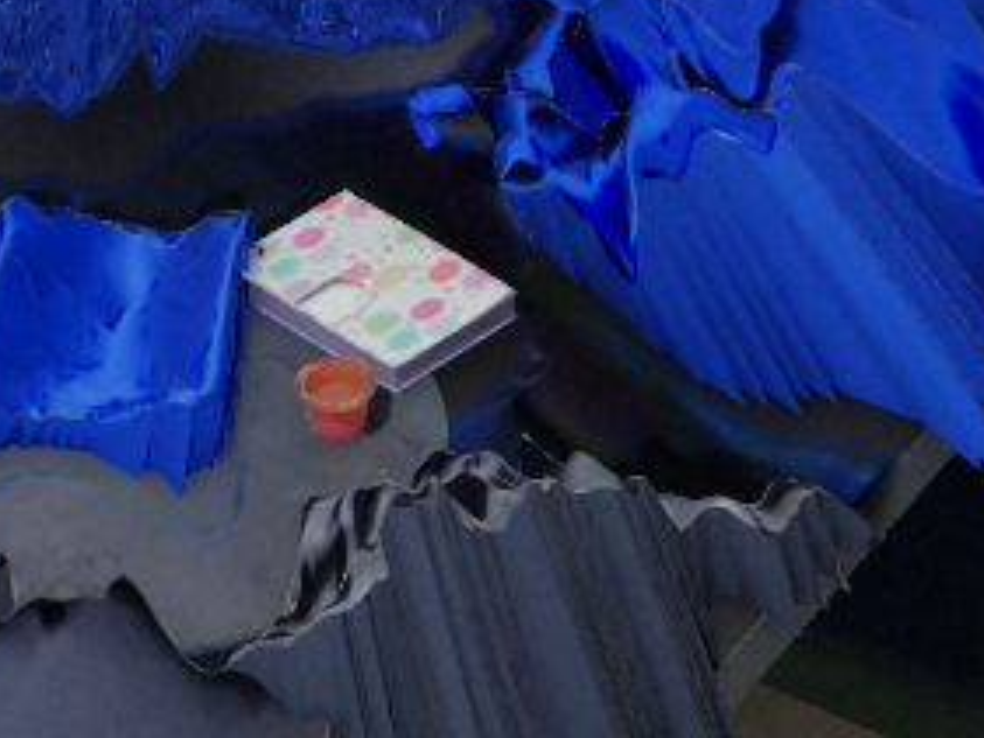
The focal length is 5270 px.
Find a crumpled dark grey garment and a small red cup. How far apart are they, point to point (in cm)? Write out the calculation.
Crumpled dark grey garment: pixel (379, 592), depth ≈ 294.5 cm
Small red cup: pixel (344, 400), depth ≈ 317.5 cm
Difference in the image plane ≈ 10.5 cm
Depth difference = 317.5 − 294.5 = 23.0 cm
Total distance = √(difference in the image plane² + depth difference²) = √(10.5² + 23.0²) = 25.3 cm
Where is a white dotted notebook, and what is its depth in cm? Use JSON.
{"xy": [362, 309], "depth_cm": 323.3}
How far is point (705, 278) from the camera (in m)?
3.223
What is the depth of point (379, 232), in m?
3.295
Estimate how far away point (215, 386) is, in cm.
317.3
